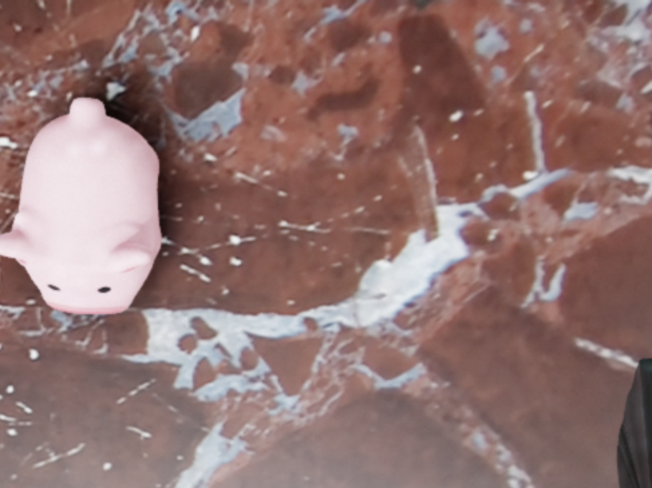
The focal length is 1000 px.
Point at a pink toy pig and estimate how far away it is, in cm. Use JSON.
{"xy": [60, 230], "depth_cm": 21.9}
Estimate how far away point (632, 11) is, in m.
0.245
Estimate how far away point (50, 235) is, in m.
0.219
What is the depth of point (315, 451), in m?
0.252
